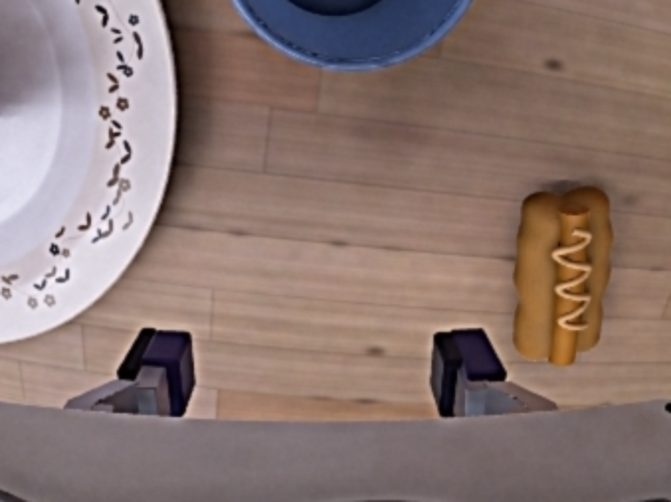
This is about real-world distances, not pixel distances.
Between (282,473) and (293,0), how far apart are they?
0.662ft

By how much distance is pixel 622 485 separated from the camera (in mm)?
117

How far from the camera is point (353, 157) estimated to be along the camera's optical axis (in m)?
0.300

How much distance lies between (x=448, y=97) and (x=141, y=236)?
0.513 feet

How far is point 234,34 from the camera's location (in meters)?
0.271

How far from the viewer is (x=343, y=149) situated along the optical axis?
11.75 inches

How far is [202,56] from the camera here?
0.901ft

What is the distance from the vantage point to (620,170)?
0.313 metres

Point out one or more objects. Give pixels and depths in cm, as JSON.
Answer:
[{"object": "hot dog toy", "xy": [565, 271], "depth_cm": 30.8}]

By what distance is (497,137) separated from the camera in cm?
30.0

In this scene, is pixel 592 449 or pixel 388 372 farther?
pixel 388 372

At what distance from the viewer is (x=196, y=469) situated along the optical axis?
0.125m

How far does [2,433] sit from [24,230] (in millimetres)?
194

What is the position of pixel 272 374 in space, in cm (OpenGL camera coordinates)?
(-3.5, -7.0, -35.4)

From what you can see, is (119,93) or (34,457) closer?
(34,457)

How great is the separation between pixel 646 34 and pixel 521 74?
7.1 cm

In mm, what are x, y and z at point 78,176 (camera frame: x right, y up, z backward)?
(-121, 33, -283)
